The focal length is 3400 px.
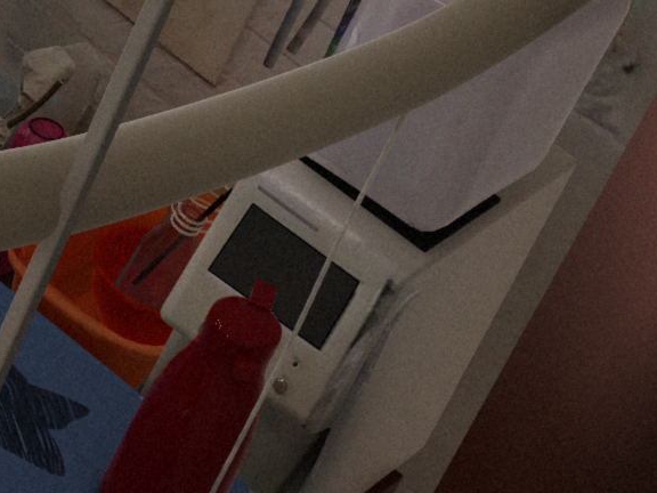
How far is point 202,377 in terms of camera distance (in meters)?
3.471

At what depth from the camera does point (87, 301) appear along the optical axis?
4.160m

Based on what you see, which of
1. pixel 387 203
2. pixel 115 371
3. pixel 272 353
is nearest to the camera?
pixel 272 353

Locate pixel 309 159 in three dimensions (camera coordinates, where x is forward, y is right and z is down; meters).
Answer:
(3.747, -0.021, -0.096)

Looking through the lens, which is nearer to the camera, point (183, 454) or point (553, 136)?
point (183, 454)

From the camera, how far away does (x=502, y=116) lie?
142.38 inches

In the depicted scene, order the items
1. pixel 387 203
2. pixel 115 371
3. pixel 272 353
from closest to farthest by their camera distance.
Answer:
pixel 272 353
pixel 387 203
pixel 115 371

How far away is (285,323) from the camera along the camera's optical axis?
3.712 m

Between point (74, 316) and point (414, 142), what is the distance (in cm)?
52.6

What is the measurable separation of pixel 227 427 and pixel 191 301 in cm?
29.9

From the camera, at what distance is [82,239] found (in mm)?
4162

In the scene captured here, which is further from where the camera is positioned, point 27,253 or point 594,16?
point 27,253

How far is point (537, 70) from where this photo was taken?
141.77 inches

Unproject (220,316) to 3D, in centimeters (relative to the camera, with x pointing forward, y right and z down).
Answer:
(345.5, -10.9, 7.1)

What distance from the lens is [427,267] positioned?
3693 millimetres

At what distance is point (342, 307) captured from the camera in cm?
368.2

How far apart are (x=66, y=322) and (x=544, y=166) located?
0.587 m

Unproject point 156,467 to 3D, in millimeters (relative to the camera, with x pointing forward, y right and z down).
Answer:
(3515, -177, 228)

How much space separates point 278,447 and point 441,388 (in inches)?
13.53

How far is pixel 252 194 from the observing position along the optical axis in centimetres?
371.3

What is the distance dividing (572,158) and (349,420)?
0.420m

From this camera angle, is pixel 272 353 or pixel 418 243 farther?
pixel 418 243

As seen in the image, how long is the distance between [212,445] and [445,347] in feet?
1.851
